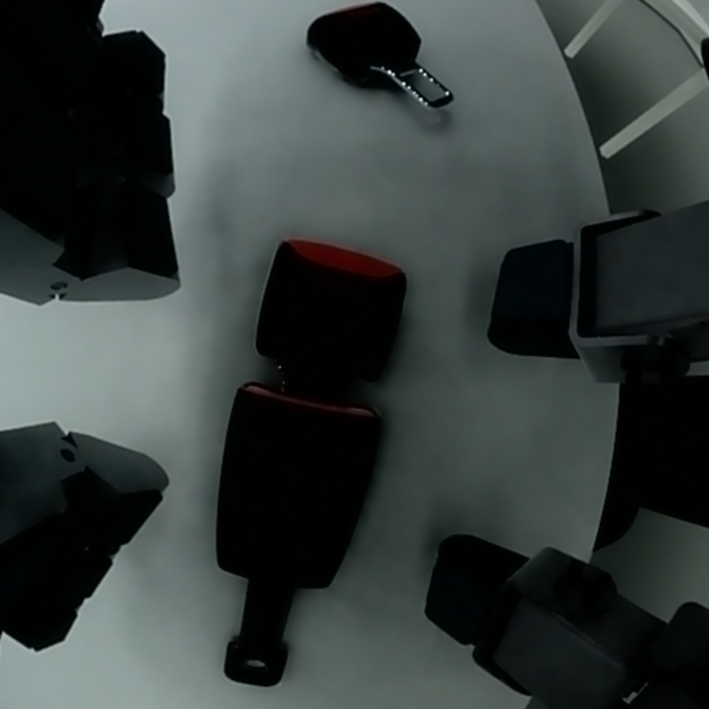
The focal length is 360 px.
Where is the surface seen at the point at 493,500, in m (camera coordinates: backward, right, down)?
(-0.154, 0.067, 0.069)

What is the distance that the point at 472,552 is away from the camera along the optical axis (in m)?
0.085

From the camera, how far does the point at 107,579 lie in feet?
0.400

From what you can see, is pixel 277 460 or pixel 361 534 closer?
pixel 277 460

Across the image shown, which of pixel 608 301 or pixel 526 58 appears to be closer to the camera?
pixel 608 301

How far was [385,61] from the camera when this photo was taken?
5.77 inches

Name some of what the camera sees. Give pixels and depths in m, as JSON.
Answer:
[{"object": "black seat belt buckle", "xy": [315, 461], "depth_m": 0.110}, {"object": "black buckle extender", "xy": [309, 338], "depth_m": 0.118}]

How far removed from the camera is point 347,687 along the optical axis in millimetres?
136

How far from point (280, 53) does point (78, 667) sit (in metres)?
0.390

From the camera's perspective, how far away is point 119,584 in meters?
0.123

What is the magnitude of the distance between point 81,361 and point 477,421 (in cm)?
18.2

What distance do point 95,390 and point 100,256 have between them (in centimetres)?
9.9

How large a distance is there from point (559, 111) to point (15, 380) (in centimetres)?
36.8

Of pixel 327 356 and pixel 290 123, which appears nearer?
pixel 327 356

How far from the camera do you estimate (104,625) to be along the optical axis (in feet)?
0.387

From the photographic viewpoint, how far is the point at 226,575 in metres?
0.133

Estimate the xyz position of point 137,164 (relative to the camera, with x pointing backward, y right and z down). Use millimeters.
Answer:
(-71, -54, -49)

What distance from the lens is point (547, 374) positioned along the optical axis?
6.42 inches
